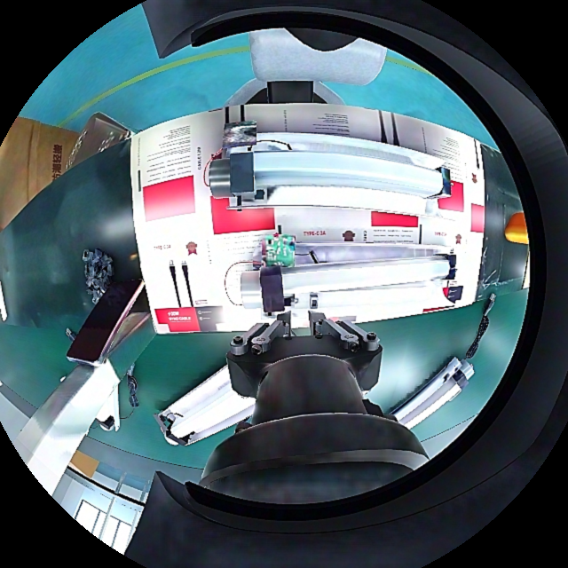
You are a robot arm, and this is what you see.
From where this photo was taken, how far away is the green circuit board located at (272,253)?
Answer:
The depth is 10.6 in.
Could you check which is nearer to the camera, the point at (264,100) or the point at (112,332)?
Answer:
Looks like the point at (112,332).
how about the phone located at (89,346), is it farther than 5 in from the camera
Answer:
yes
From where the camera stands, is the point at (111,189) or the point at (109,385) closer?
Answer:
the point at (109,385)
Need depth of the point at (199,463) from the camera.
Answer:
It's 20.3 in away.
